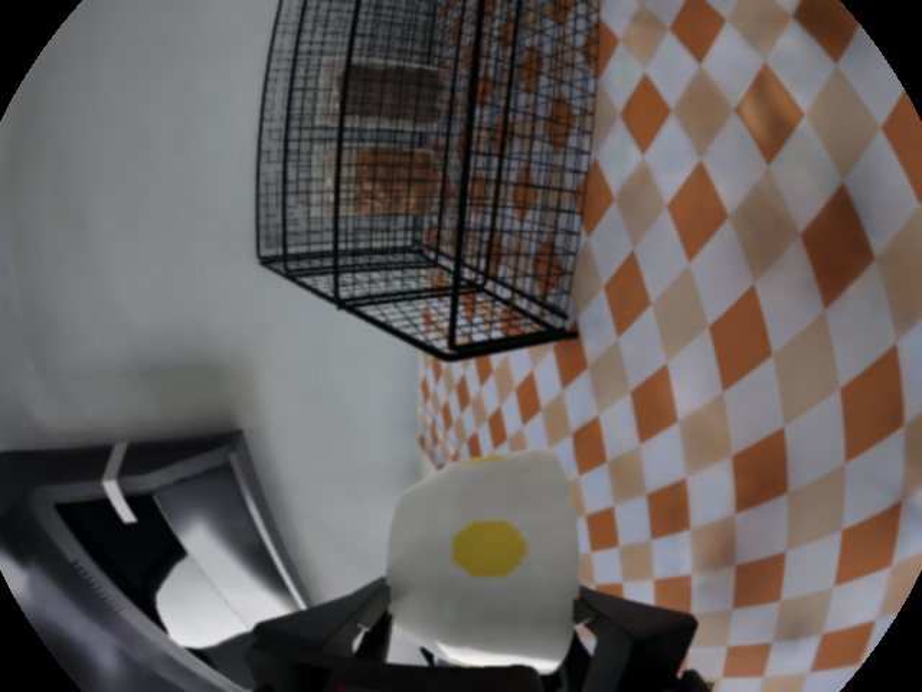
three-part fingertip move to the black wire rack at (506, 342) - Right 21 mm, up 113 mm, forward 68 mm
